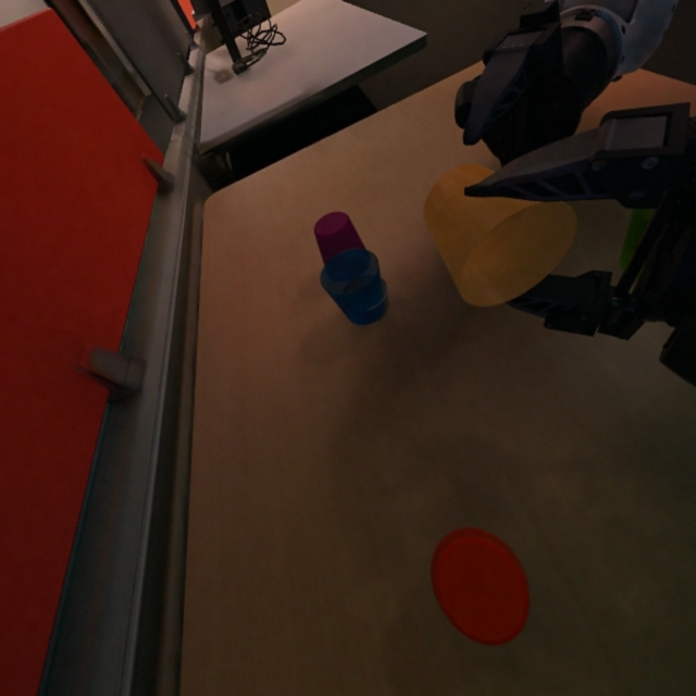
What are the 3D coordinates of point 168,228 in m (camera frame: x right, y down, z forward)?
(-0.399, -0.264, 0.707)

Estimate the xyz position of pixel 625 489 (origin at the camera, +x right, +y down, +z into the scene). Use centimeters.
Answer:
(23.7, 12.1, 27.2)

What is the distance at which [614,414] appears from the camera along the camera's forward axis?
0.303m

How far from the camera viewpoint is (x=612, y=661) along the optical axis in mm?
225

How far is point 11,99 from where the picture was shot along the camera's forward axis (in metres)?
0.466

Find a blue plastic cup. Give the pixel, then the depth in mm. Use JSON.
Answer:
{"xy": [368, 297], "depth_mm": 397}

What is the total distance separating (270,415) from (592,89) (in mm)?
461

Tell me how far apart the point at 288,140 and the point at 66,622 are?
1380 millimetres

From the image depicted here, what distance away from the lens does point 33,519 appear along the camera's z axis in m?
0.303

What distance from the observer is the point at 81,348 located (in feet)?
1.368

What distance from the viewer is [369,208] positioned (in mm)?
598

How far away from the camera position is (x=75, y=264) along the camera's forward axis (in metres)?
0.463

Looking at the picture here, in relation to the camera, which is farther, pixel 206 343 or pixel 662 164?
pixel 206 343

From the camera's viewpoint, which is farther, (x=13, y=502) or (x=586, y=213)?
(x=586, y=213)

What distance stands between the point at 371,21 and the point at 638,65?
1.299 meters

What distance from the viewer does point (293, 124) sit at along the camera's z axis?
1249 mm

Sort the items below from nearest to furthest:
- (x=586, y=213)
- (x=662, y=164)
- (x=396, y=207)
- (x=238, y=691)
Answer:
(x=662, y=164)
(x=238, y=691)
(x=586, y=213)
(x=396, y=207)

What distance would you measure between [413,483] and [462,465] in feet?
0.171

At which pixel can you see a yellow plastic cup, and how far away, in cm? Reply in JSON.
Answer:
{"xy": [530, 236], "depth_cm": 23.1}
